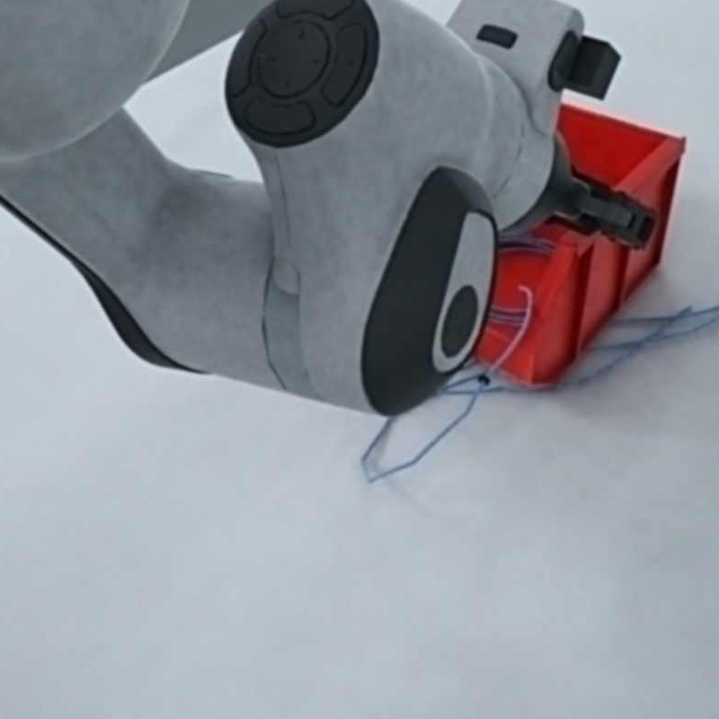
please estimate depth for point (415, 119)
A: 372 millimeters B: 1342 millimeters C: 2551 millimeters D: 706 millimeters
A
Guess how far point (307, 414) is from the lens.
A: 235 millimeters B: 785 millimeters C: 430 millimeters D: 1436 millimeters
B
Any idea how far point (415, 119) is from point (307, 414)?
A: 440 millimeters B: 717 millimeters
A
Find which of point (364, 139) and point (282, 537) lies farther from the camera.
A: point (364, 139) B: point (282, 537)
B
What's the depth to point (508, 296)?
A: 844 millimeters B: 205 millimeters C: 328 millimeters D: 526 millimeters
A
Can you estimate how far point (364, 139) is from point (508, 296)?
A: 2108 millimeters B: 4314 millimeters C: 1030 millimeters D: 504 millimeters
D
Estimate how far from the lens point (282, 60) is.
A: 699 millimeters B: 367 millimeters C: 192 millimeters
B
